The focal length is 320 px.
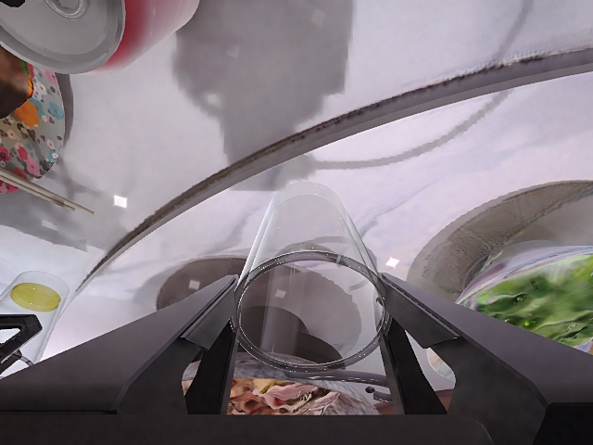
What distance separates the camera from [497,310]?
281 millimetres

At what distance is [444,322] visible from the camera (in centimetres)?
7.1

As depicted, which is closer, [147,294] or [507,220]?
[507,220]

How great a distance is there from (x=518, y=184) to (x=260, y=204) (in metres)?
0.213

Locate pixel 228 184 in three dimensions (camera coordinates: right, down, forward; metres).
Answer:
(-0.056, -0.032, 0.265)

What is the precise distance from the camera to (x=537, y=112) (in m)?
0.224

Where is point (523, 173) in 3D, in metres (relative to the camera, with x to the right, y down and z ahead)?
(0.182, -0.039, 0.256)

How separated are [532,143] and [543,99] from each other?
3.3 cm

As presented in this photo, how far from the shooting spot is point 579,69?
0.692 feet

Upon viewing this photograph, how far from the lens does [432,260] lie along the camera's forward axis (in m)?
0.321

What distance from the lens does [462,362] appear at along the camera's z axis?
0.064 m

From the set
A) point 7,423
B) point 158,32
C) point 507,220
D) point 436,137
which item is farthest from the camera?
point 507,220

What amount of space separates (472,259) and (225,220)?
24.4 centimetres

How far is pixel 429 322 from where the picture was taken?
7.3cm

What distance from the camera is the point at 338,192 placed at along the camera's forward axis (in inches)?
10.45

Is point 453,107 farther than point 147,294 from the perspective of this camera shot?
No

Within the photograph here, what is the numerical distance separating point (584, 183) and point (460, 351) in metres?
0.289
